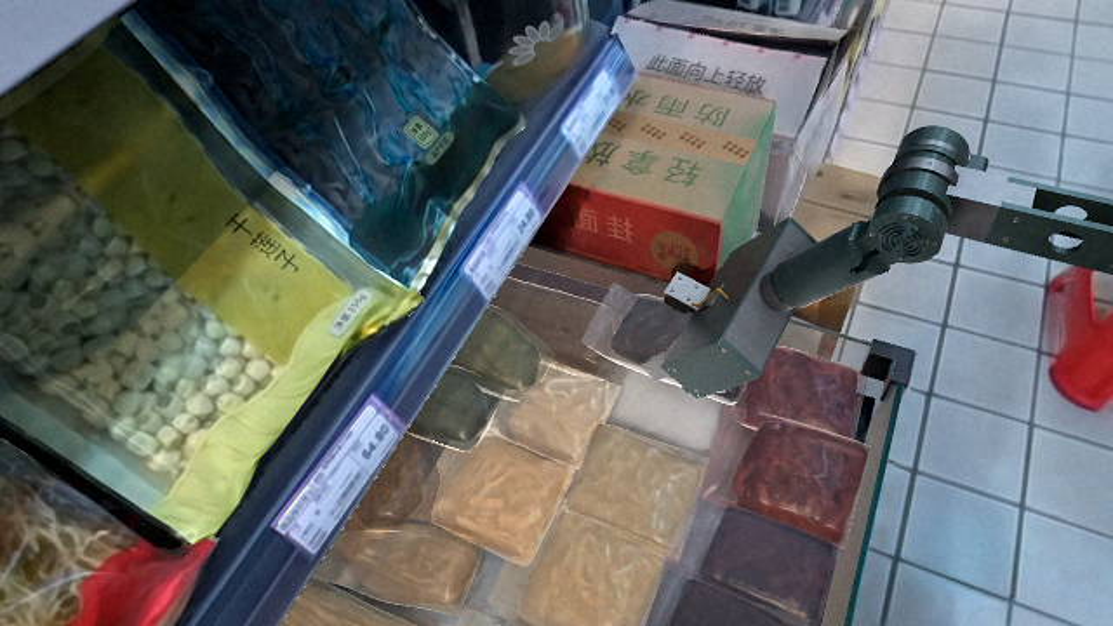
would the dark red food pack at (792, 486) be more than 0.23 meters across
Nope
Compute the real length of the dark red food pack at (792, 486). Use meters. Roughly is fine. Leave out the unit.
0.15
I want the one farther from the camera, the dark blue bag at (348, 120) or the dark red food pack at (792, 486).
dark red food pack
